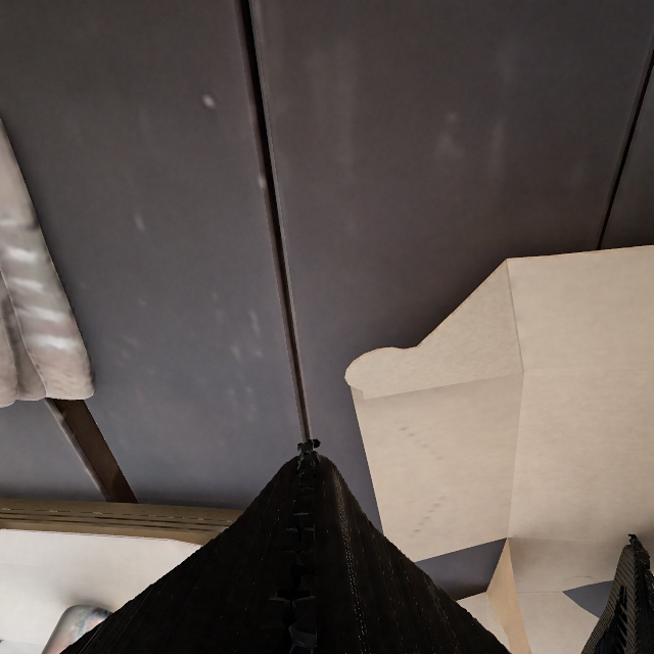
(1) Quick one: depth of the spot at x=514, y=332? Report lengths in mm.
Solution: 145 millimetres
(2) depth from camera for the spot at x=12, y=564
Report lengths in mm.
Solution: 299 millimetres
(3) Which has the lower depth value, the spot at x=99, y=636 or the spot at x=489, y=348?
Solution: the spot at x=99, y=636
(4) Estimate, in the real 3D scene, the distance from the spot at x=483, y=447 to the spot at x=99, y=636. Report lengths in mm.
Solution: 161 millimetres
